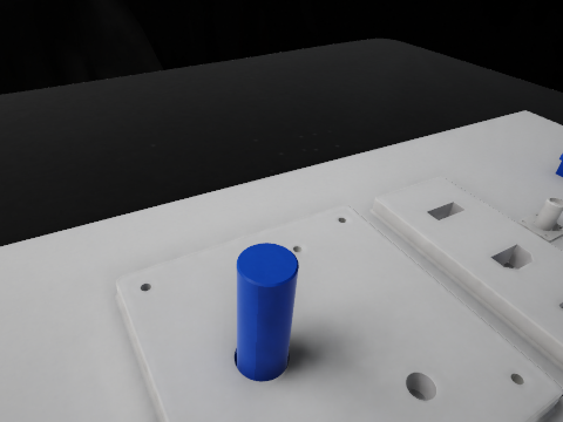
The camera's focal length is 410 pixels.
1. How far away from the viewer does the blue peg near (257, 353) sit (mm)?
The distance from the camera to the blue peg near (257, 353) is 116 millimetres.
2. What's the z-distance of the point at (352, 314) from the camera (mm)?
From the lens, the point at (352, 314) is about 146 millimetres away.
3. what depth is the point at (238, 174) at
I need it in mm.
The camera sees the point at (238, 174) at a depth of 244 millimetres.
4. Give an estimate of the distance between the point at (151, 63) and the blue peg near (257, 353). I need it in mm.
The point at (151, 63) and the blue peg near (257, 353) sit about 1129 millimetres from each other.
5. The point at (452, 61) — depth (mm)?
The z-distance from the camera to the point at (452, 61) is 462 millimetres.
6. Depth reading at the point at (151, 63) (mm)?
The point at (151, 63) sits 1102 millimetres from the camera.
